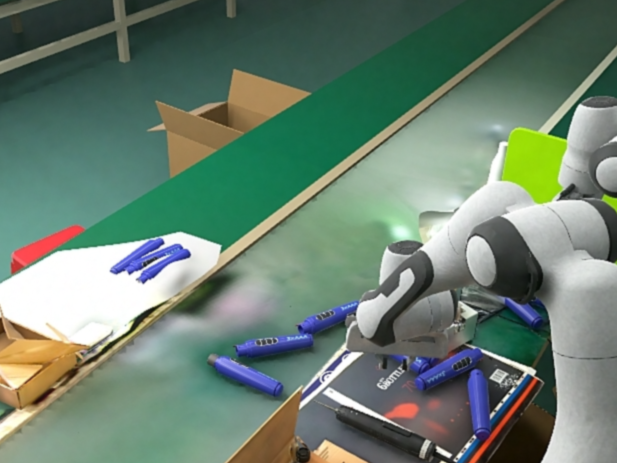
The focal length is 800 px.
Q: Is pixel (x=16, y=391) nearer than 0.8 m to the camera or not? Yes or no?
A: no
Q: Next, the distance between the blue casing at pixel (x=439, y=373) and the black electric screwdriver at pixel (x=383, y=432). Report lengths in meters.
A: approx. 0.21 m
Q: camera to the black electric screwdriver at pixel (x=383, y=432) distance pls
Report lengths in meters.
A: approx. 1.53 m
